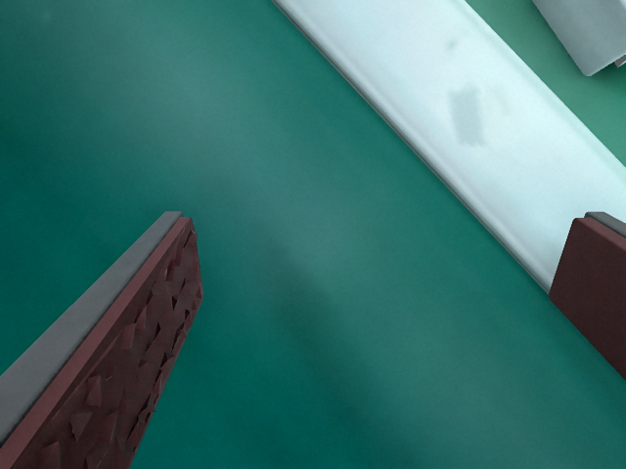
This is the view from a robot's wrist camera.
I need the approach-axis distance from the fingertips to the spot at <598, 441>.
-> 9 millimeters.
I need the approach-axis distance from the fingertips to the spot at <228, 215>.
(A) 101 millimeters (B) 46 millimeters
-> B
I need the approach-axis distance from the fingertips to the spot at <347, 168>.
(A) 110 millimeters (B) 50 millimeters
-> B
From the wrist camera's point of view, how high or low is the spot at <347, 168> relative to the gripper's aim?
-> 4 millimeters up.
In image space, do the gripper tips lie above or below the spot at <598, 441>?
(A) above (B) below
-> A
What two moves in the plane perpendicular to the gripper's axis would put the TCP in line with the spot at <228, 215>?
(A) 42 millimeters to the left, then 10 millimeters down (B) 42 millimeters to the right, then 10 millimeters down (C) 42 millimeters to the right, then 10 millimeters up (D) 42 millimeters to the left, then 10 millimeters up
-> A
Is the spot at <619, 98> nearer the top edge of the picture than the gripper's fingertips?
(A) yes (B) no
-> A
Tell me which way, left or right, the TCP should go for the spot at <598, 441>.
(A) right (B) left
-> A
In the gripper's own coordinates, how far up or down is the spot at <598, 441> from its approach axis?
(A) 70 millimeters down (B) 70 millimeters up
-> A
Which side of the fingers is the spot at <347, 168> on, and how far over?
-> 3 millimeters to the left.
